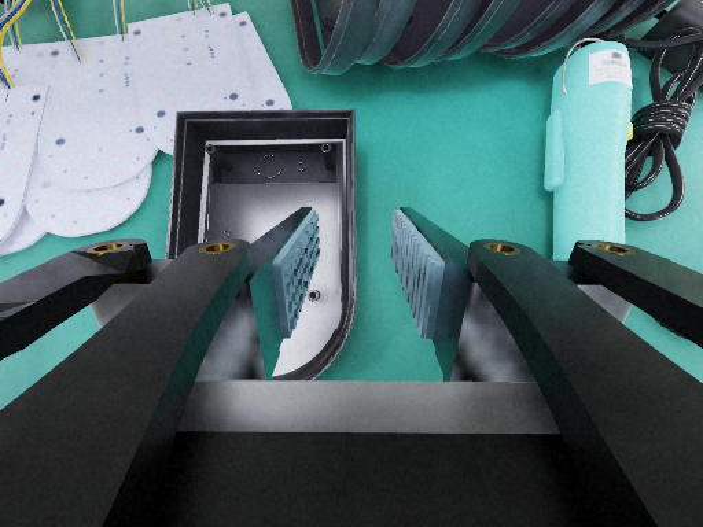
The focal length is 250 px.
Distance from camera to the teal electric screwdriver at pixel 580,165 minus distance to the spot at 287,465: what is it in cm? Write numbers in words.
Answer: Fifteen centimetres
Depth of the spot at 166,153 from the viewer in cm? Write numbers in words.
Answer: Twenty centimetres
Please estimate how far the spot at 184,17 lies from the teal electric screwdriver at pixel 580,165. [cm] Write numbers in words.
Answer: Thirty-five centimetres
